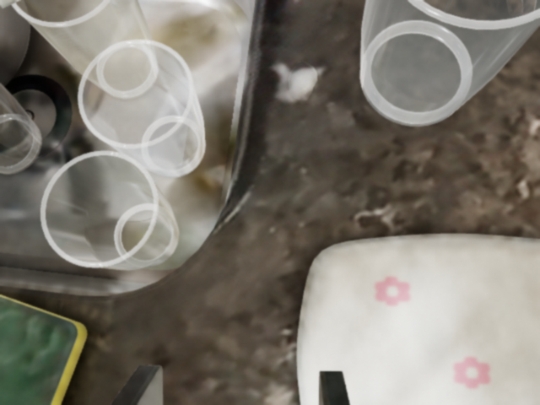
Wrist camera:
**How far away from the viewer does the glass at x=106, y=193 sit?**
16.8 inches

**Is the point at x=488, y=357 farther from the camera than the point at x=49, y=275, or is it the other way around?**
the point at x=49, y=275

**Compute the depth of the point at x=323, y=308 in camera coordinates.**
11.4 inches

